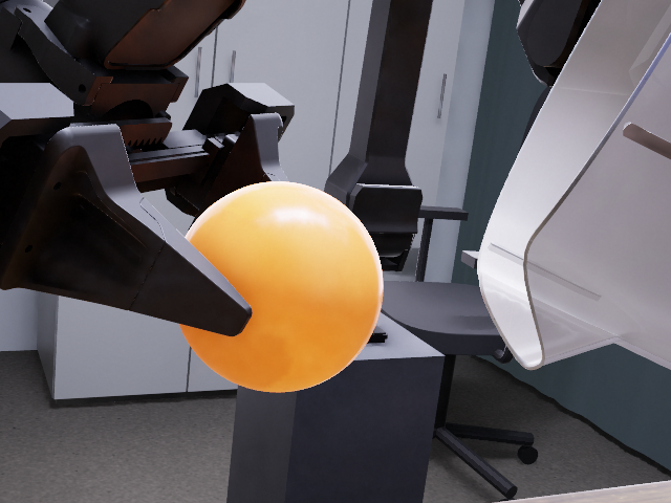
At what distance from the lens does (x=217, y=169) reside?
14.47 inches

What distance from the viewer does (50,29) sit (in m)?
0.31

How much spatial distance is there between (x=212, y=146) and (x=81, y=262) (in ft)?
0.34

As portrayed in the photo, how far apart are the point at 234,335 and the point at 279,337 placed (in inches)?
0.57

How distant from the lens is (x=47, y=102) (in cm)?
25.8

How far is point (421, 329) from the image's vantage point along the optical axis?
7.012ft

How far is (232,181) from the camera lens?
1.183 feet

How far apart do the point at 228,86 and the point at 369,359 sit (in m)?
0.41

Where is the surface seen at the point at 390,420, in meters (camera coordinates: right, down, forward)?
(0.049, 0.149, 0.765)

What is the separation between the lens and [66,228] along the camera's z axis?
0.28 meters

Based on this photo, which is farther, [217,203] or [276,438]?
[276,438]

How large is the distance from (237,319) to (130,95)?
103 mm

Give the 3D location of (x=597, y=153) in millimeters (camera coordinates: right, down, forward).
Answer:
(55, -21, 185)

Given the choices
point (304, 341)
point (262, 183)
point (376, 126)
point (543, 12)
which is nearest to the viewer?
point (304, 341)

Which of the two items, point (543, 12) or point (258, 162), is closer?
point (258, 162)

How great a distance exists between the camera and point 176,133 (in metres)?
0.36

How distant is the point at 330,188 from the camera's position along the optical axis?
746mm
